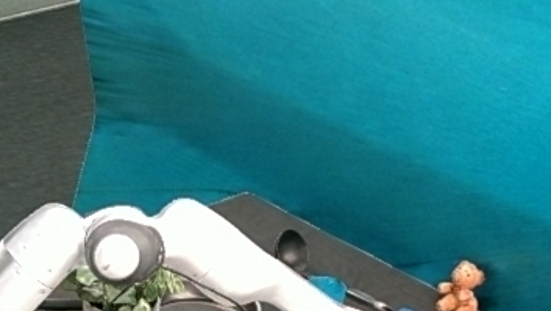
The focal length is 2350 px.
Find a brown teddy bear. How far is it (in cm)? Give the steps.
Position in the image: (461, 302)
Edge pixels: (453, 310), (465, 261)
Span in pixels = sqrt((465 - 453)^2 + (310 - 261)^2) = 50 px
Actual span ≈ 9.8 cm
Depth = focal length * actual span / span in pixels = 2350 * 9.8 / 50 = 460.6 cm
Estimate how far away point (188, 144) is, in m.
4.96
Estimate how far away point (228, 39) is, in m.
4.69
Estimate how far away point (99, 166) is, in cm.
515.6
